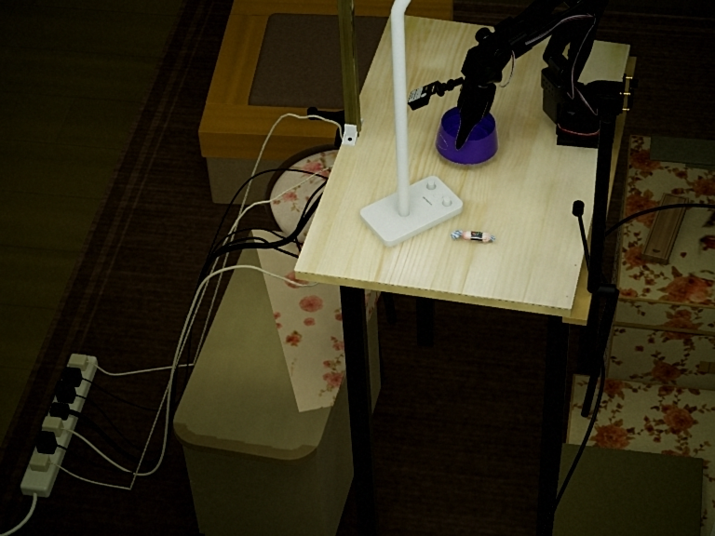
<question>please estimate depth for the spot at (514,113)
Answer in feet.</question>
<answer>Estimated at 8.3 ft.</answer>
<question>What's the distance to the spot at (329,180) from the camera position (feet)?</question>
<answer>Maybe 8.0 ft.</answer>
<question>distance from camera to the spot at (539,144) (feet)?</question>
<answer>I'd estimate 8.2 ft.</answer>
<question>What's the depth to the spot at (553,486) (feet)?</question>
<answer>Estimated at 8.6 ft.</answer>
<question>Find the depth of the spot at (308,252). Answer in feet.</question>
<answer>7.7 ft from the camera.</answer>
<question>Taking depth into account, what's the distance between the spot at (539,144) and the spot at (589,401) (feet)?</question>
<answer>~1.3 ft</answer>
